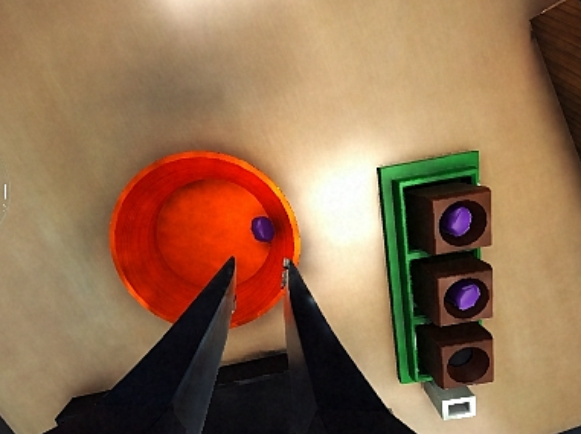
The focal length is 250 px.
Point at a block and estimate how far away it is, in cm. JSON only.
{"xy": [420, 203], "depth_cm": 12.4}
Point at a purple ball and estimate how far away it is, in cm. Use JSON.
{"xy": [452, 221], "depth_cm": 11.7}
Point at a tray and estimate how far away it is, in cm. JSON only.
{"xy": [429, 177], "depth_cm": 12.9}
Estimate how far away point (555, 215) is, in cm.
14.7
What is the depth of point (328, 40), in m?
0.127
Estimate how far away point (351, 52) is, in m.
0.128
